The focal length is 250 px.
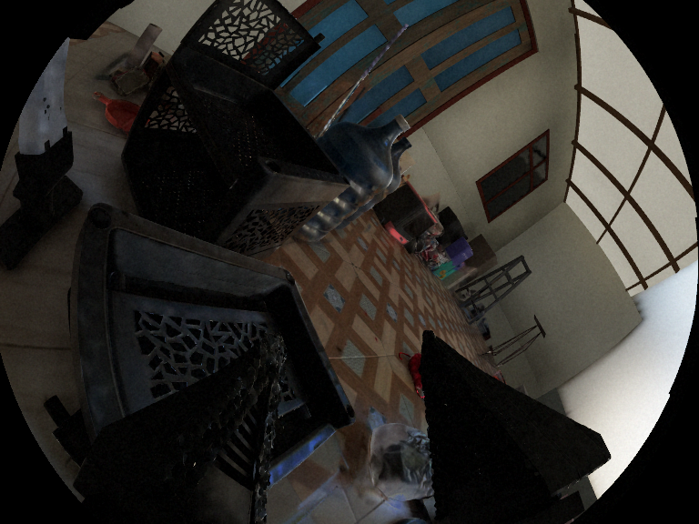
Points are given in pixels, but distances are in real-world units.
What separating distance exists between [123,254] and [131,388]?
0.437 feet

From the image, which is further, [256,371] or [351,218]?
[351,218]

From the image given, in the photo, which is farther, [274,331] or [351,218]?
[351,218]

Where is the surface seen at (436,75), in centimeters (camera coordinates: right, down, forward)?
(59.1, -127.2, 128.5)

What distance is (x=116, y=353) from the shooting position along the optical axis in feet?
0.444

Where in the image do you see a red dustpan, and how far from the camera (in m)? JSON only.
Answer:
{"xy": [116, 110], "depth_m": 0.361}

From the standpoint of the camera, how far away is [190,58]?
10.53 inches

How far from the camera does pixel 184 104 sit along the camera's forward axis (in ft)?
0.815

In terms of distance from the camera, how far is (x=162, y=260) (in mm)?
223

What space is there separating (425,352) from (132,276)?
11.99 inches

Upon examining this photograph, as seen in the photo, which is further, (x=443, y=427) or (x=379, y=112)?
(x=379, y=112)

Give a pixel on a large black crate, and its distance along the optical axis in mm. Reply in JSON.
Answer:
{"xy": [275, 184], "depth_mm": 267}

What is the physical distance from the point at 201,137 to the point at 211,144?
0.025 metres

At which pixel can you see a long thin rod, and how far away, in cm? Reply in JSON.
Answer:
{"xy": [398, 34], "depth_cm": 94.4}

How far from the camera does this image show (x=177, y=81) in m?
0.244

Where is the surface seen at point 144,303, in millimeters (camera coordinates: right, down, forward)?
(-209, 42, 190)

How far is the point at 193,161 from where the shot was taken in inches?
20.91

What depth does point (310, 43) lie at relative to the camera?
0.428 metres

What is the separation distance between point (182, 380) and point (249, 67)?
592 millimetres

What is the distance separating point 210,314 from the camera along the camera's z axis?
276 millimetres
